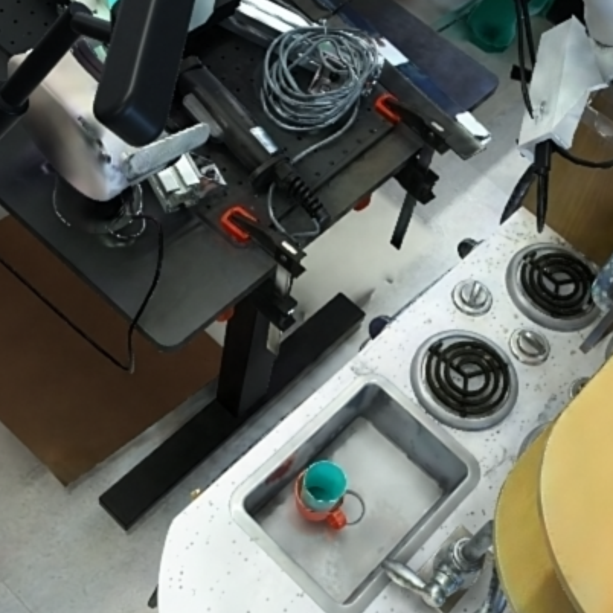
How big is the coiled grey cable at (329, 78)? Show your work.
Real size ≈ 13.2 cm
Opposite edges: (262, 78), (372, 78)
Size in the image = 372 - 262 = 110 px
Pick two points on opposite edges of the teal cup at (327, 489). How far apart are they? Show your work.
Real size ≈ 4.9 cm
Opposite edges: (303, 477), (341, 496)
Size in the image = √((341 - 303)² + (496 - 477)²) = 42 px
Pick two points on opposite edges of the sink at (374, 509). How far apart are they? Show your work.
Real size ≈ 18.6 cm
Opposite edges: (297, 432), (417, 551)
Size in the image = √((417 - 297)² + (551 - 432)²) = 169 px
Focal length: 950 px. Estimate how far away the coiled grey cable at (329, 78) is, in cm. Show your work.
Depth = focal length × real size / size in the image = 950 × 13.2 / 110 = 114.0 cm
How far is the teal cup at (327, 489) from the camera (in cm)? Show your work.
Depth = focal length × real size / size in the image = 950 × 4.9 / 42 = 110.8 cm
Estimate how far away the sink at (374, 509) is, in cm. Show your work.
Depth = focal length × real size / size in the image = 950 × 18.6 / 169 = 104.6 cm
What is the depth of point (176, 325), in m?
0.979
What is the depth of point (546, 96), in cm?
74.8
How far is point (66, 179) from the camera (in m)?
0.965
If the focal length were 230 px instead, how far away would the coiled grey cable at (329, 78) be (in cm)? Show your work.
Depth = focal length × real size / size in the image = 230 × 13.2 / 110 = 27.6 cm
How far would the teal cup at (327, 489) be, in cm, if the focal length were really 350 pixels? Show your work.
Depth = focal length × real size / size in the image = 350 × 4.9 / 42 = 40.8 cm
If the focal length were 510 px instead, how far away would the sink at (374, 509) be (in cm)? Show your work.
Depth = focal length × real size / size in the image = 510 × 18.6 / 169 = 56.1 cm
